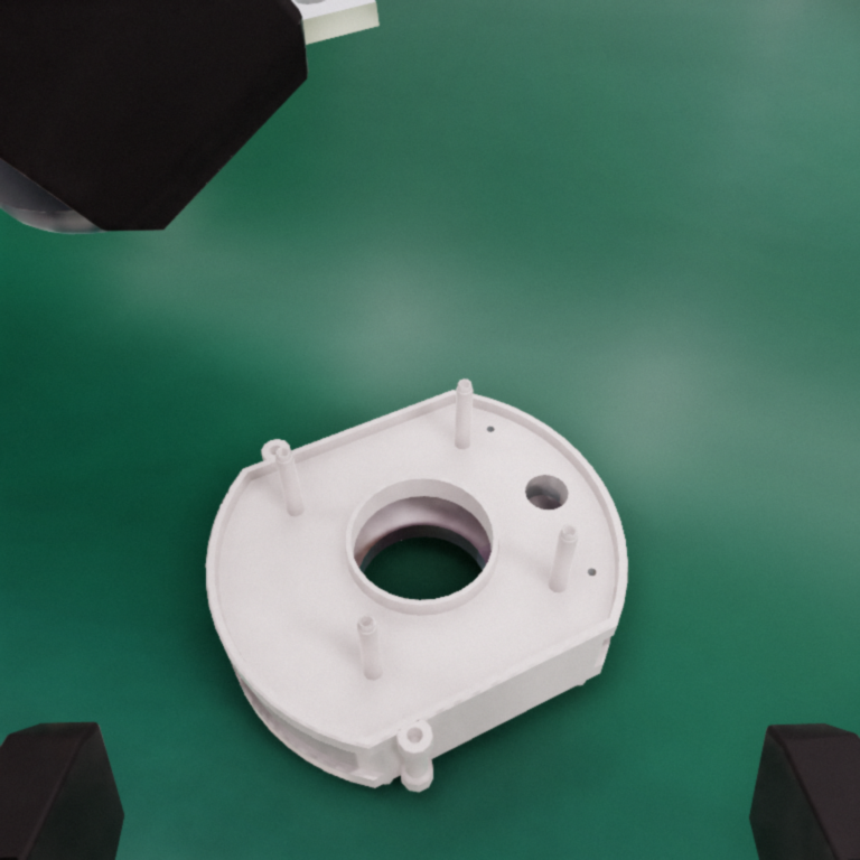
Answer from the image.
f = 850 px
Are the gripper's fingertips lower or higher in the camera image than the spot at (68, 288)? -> The gripper's fingertips are lower in the camera image.
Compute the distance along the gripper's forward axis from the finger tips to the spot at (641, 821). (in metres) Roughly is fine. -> I'd say 0.03 m.
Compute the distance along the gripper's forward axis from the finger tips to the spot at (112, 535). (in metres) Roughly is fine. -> I'd say 0.09 m.
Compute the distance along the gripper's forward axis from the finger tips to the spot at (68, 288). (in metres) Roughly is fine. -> I'd say 0.16 m.
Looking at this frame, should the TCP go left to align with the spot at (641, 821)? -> no
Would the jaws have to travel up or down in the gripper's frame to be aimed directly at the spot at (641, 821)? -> The gripper should go down.
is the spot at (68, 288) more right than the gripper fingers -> no
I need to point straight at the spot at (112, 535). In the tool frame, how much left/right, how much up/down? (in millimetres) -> It's 68 mm left and 26 mm down.
